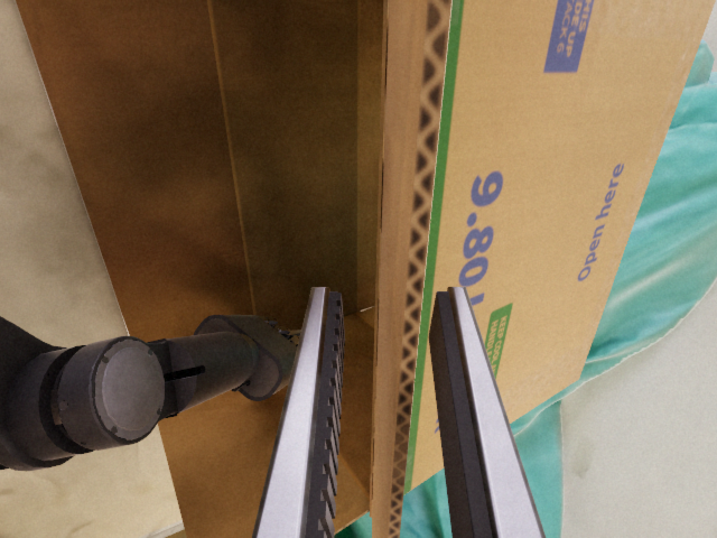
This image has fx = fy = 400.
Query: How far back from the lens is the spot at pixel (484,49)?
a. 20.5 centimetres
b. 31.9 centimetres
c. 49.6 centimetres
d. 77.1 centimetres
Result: a.
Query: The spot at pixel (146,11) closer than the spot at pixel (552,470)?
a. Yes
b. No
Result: a.
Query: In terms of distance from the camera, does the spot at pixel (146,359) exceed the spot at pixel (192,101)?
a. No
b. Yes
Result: a.
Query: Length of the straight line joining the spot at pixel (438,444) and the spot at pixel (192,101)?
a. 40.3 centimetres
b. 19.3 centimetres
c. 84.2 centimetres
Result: a.
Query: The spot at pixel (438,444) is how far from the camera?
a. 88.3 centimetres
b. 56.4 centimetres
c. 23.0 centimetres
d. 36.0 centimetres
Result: d.
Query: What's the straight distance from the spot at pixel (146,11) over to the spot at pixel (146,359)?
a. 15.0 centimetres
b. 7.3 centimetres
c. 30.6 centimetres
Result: c.
